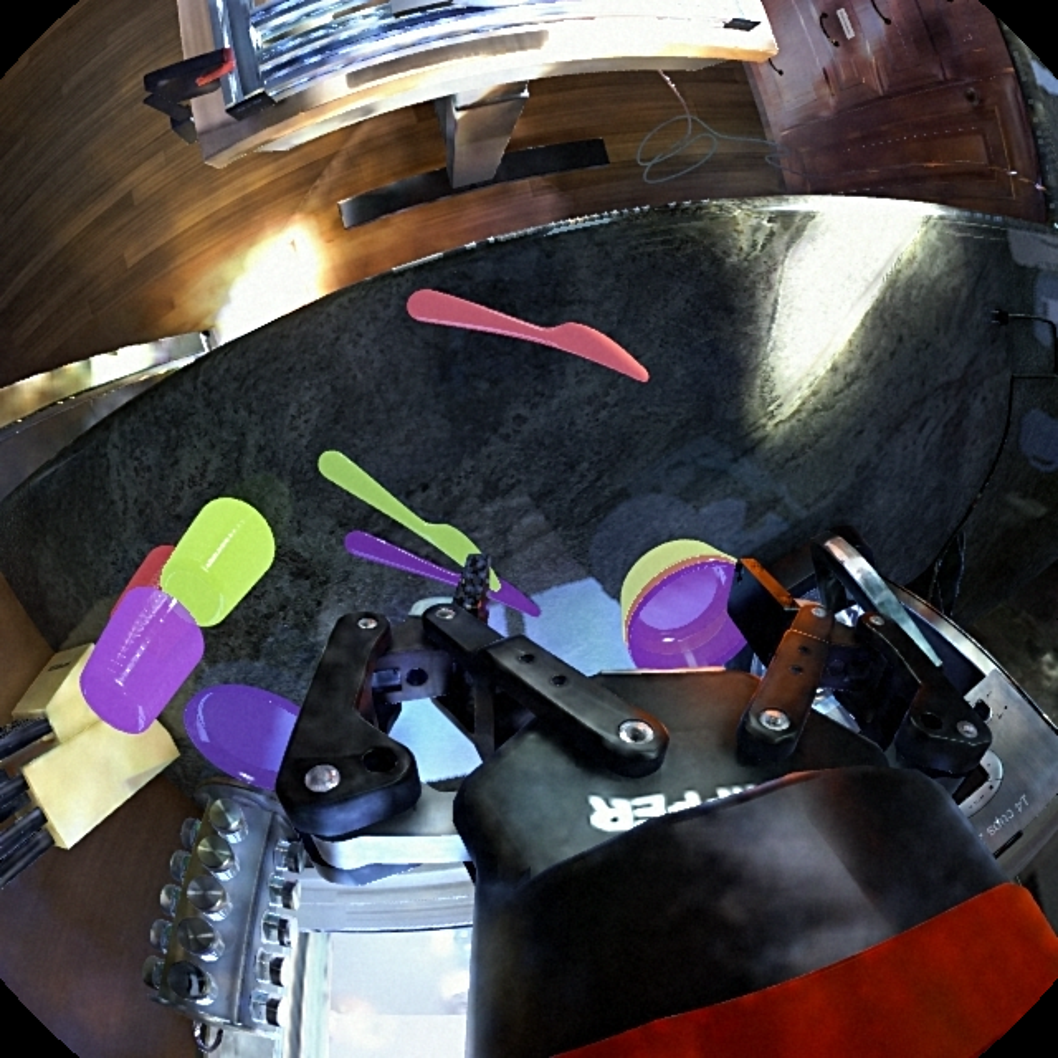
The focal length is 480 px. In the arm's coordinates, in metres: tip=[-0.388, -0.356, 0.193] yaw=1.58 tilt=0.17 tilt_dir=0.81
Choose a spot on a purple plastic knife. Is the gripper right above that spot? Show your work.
Purple plastic knife: at (407, 562)
Spot straight below the gripper: (538, 429)
Offset right in the picture ~ -0.100 m
Offset up in the picture ~ -0.103 m
Picture right, in the arm's axes = (cos(yaw), sin(yaw)) = (cos(1.58), sin(1.58)) = (-0.009, 1.000)
Picture up, in the arm's axes = (-sin(yaw), cos(yaw)) = (-1.000, -0.009)
Move = offset right * picture right + offset up * picture up = -0.100 * (-0.009, 1.000) + (-0.103) * (-1.000, -0.009) = (0.104, -0.099) m
Target = tip + move = (-0.388, -0.356) + (0.104, -0.099) = (-0.284, -0.455) m
Length of the move = sqrt(0.104**2 + (-0.099)**2) = 0.144 m
Lined up (within 0.02 m)? 0.144 >= 0.02, so no
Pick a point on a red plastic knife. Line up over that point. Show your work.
Red plastic knife: at (587, 346)
Spot straight below the gripper: (538, 429)
Offset right in the picture ~ 0.032 m
Offset up in the picture ~ 0.062 m
Picture right, in the arm's axes = (cos(yaw), sin(yaw)) = (cos(1.58), sin(1.58)) = (-0.009, 1.000)
Picture up, in the arm's axes = (-sin(yaw), cos(yaw)) = (-1.000, -0.009)
Move = offset right * picture right + offset up * picture up = 0.032 * (-0.009, 1.000) + 0.062 * (-1.000, -0.009) = (-0.062, 0.031) m
Target = tip + move = (-0.388, -0.356) + (-0.062, 0.031) = (-0.450, -0.325) m
Length of the move = sqrt((-0.062)**2 + 0.031**2) = 0.069 m
Lined up already (within 0.02 m)? 0.069 >= 0.02, so no
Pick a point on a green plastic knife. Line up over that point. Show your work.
Green plastic knife: at (443, 538)
Spot straight below the gripper: (538, 429)
Offset right in the picture ~ -0.071 m
Offset up in the picture ~ -0.082 m
Picture right, in the arm's axes = (cos(yaw), sin(yaw)) = (cos(1.58), sin(1.58)) = (-0.009, 1.000)
Picture up, in the arm's axes = (-sin(yaw), cos(yaw)) = (-1.000, -0.009)
Move = offset right * picture right + offset up * picture up = -0.071 * (-0.009, 1.000) + (-0.082) * (-1.000, -0.009) = (0.083, -0.070) m
Target = tip + move = (-0.388, -0.356) + (0.083, -0.070) = (-0.305, -0.426) m
Length of the move = sqrt(0.083**2 + (-0.070)**2) = 0.109 m
Lined up already (within 0.02 m)? 0.109 >= 0.02, so no
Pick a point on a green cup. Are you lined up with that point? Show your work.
Green cup: at (243, 538)
Spot straight below the gripper: (538, 429)
Offset right in the picture ~ -0.222 m
Offset up in the picture ~ -0.064 m
Picture right, in the arm's axes = (cos(yaw), sin(yaw)) = (cos(1.58), sin(1.58)) = (-0.009, 1.000)
Picture up, in the arm's axes = (-sin(yaw), cos(yaw)) = (-1.000, -0.009)
Move = offset right * picture right + offset up * picture up = -0.222 * (-0.009, 1.000) + (-0.064) * (-1.000, -0.009) = (0.066, -0.221) m
Target = tip + move = (-0.388, -0.356) + (0.066, -0.221) = (-0.322, -0.577) m
Length of the move = sqrt(0.066**2 + (-0.221)**2) = 0.231 m
Lined up (within 0.02 m)? 0.231 >= 0.02, so no
